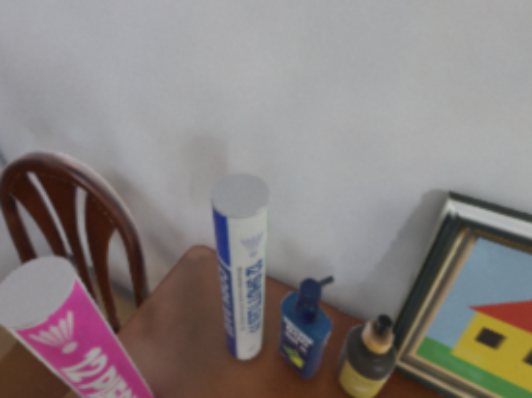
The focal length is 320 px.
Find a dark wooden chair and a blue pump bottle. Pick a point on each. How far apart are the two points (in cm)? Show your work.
Dark wooden chair: at (64, 169), depth ≈ 69.1 cm
Blue pump bottle: at (298, 350), depth ≈ 51.7 cm
Offset in the image plane ≈ 54.9 cm
Depth offset = 69.1 - 51.7 = 17.4 cm
Straight-line distance = √(offset in the image plane² + depth offset²) = √(54.9² + 17.4²) = 57.6 cm
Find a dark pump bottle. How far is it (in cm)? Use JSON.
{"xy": [362, 379], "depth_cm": 48.7}
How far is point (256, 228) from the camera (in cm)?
36.9
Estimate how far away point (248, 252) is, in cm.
39.0
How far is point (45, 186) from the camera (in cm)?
76.0
